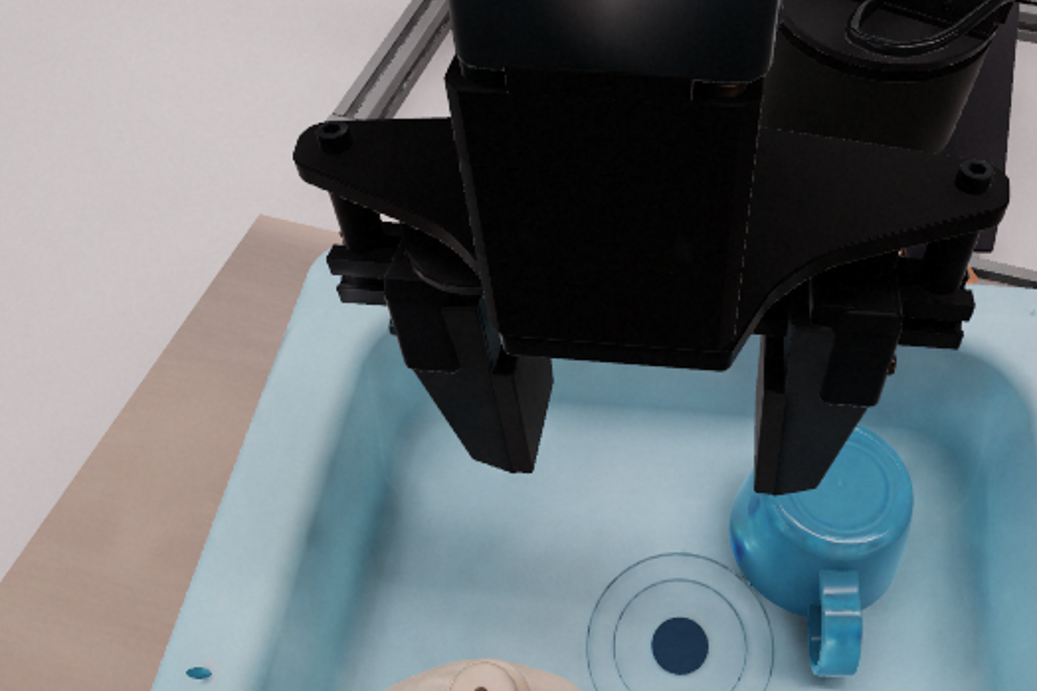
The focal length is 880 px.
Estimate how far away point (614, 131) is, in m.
0.080
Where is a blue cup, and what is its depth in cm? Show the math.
Location: (844, 519)
Endpoints: (732, 506), (896, 573)
Apparent span = √((896 - 732)² + (573 - 506)²) = 177 px
Physical span ≈ 5.4 cm
Distance from the camera = focal length × physical span / apparent span = 880 × 5.4 / 177 = 26.8 cm
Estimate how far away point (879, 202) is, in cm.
12.0
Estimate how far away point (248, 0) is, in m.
0.543
